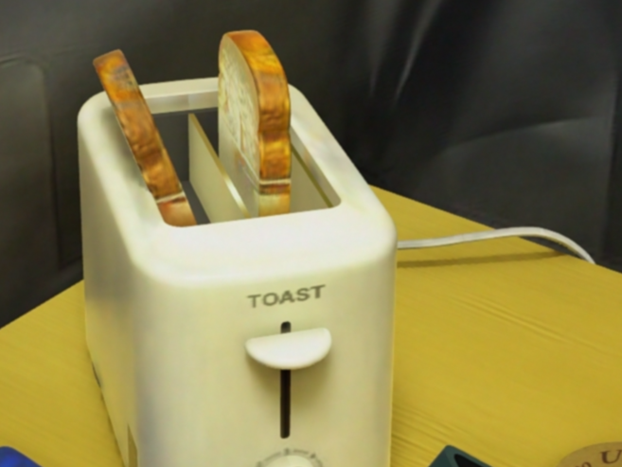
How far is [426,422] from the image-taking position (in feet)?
2.719

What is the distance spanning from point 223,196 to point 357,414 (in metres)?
0.134

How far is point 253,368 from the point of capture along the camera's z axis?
2.217 ft

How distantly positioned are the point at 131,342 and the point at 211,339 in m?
0.053

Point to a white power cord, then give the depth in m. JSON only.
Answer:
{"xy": [513, 230], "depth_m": 0.956}

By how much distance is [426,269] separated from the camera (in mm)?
973

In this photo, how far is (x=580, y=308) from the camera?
0.935 metres

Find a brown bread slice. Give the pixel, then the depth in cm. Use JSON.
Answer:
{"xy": [130, 98], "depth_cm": 70.3}

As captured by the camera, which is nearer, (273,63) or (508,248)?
(273,63)

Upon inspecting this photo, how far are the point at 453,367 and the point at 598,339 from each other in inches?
3.88

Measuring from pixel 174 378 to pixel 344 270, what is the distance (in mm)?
92

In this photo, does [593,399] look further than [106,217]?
Yes

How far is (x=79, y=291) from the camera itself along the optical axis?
3.085 feet

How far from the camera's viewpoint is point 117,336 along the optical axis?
73.8 centimetres

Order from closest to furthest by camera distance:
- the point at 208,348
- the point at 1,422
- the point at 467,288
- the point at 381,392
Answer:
1. the point at 208,348
2. the point at 381,392
3. the point at 1,422
4. the point at 467,288

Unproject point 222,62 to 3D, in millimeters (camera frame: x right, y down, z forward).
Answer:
(-47, -91, 783)

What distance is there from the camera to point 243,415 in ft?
2.253

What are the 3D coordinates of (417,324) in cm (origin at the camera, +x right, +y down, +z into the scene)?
(6.7, 5.7, 91.5)

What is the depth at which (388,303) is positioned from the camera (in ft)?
2.276
